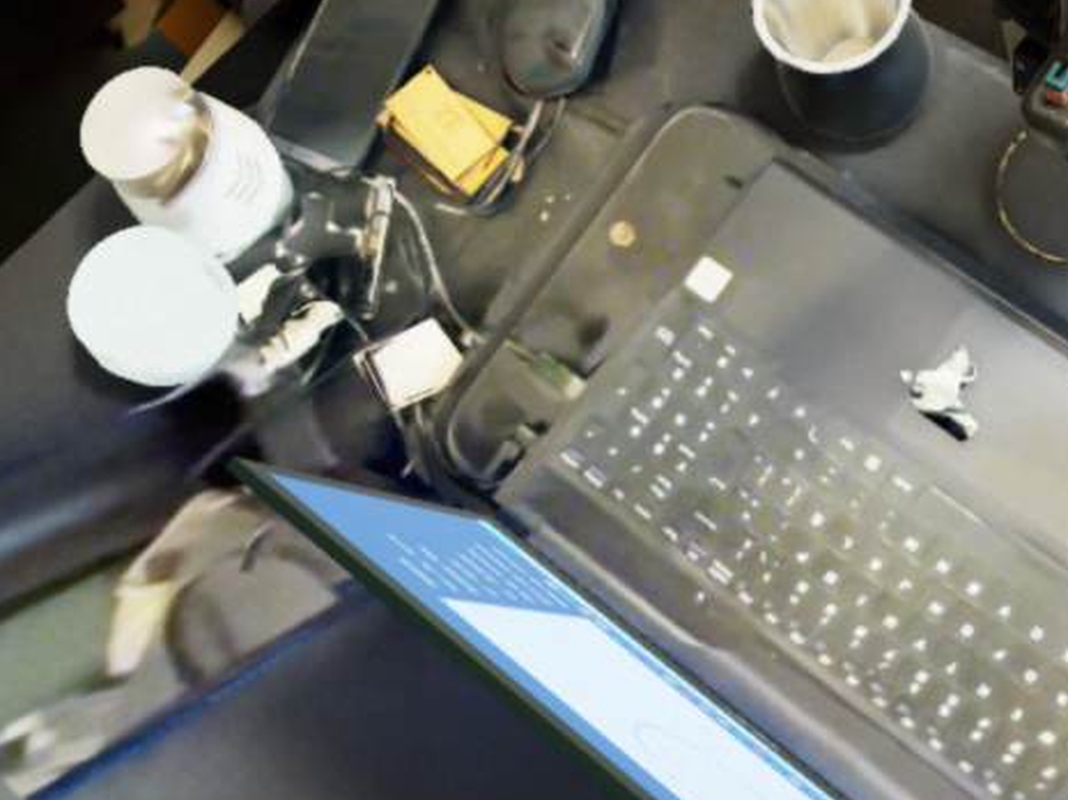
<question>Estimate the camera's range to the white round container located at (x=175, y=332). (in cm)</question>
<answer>Approximately 108.0 centimetres.</answer>
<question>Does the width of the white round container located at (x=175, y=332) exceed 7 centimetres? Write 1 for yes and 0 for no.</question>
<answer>1</answer>
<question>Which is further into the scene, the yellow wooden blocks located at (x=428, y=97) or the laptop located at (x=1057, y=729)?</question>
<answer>The yellow wooden blocks.</answer>
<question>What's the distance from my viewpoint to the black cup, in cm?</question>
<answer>Approximately 104.0 centimetres.</answer>
